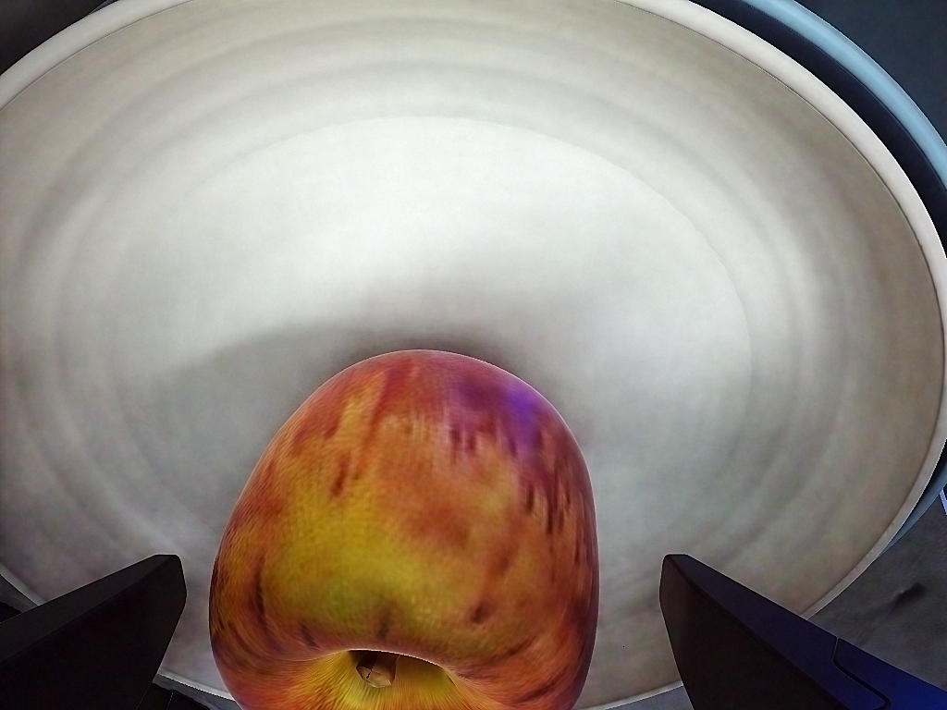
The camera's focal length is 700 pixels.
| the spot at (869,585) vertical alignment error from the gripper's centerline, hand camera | 8.4 centimetres down |
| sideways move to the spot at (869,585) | 14.8 centimetres to the right |
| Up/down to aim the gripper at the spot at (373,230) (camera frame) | up |
